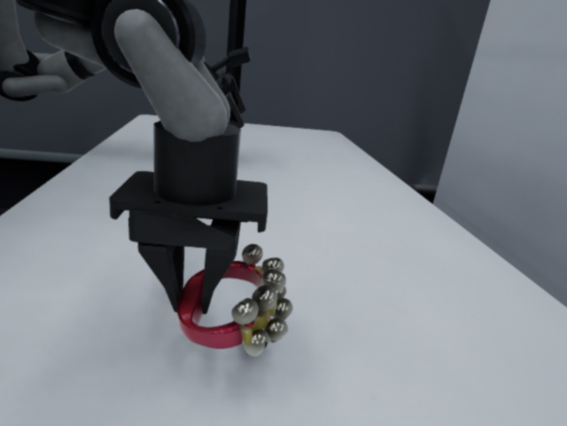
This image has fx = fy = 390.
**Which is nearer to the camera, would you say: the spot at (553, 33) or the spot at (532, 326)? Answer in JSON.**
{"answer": "spot at (532, 326)"}

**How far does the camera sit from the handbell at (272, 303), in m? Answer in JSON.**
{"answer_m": 0.279}

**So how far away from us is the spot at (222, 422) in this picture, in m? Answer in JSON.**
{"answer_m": 0.277}

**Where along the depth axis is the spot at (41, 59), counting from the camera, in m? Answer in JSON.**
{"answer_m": 0.763}

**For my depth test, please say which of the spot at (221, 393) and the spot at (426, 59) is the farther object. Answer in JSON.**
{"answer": "spot at (426, 59)"}

